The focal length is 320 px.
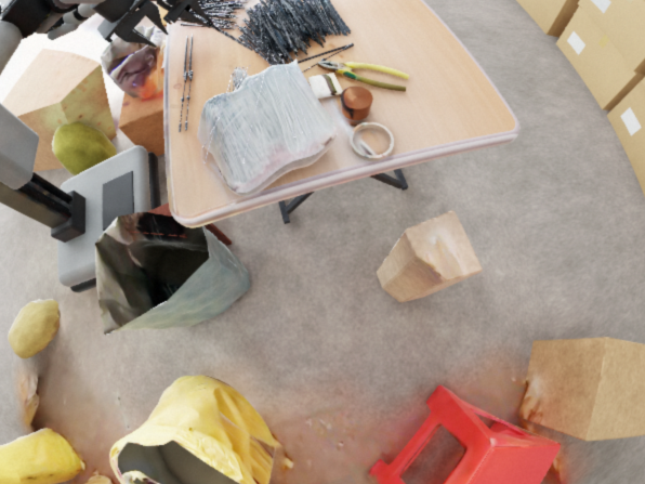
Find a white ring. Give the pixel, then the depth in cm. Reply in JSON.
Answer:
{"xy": [376, 158], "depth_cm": 51.7}

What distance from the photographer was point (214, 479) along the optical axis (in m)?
0.703

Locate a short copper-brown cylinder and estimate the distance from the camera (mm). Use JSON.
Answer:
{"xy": [355, 106], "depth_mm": 517}

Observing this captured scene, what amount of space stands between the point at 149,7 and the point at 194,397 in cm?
87.5

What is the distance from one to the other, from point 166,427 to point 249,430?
23.1 centimetres

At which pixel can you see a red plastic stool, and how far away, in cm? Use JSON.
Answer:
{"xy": [512, 452], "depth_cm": 45.9}

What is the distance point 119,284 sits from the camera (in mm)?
734

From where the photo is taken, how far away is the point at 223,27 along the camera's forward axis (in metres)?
0.653

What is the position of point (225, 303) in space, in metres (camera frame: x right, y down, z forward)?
(-0.320, 0.203, 0.993)

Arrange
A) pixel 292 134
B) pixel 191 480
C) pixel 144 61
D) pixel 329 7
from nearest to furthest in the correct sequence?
pixel 292 134 → pixel 329 7 → pixel 191 480 → pixel 144 61

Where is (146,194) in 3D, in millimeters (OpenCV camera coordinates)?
(-639, -174, 1016)

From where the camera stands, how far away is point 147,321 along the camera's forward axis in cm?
70.8

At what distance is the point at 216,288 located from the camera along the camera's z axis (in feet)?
2.729

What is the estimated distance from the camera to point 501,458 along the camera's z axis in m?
0.456

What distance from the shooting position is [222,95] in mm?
480

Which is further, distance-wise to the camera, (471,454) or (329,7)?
(329,7)

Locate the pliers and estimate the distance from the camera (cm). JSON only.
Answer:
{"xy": [336, 65], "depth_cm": 58.8}

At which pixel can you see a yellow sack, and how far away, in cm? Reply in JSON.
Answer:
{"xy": [216, 440], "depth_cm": 63.8}

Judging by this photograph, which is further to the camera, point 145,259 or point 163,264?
point 163,264

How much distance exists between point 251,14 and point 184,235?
0.588m

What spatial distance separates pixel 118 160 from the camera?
102.8 centimetres

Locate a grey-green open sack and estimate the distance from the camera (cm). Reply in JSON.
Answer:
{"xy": [174, 275], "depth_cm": 92.8}

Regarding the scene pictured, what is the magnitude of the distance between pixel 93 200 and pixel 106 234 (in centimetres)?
45.2
